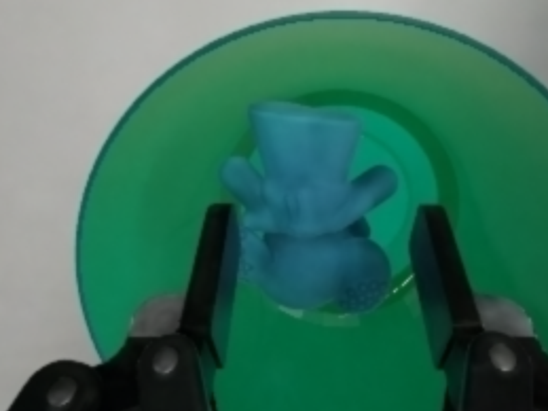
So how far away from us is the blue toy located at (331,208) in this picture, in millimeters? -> 160 mm.
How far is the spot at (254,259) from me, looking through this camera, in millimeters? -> 171 mm.
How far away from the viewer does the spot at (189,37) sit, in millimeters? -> 182 mm.
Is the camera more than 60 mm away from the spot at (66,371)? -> Yes.
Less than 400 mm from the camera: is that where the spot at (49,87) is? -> Yes.
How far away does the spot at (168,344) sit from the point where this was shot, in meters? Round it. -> 0.09 m.
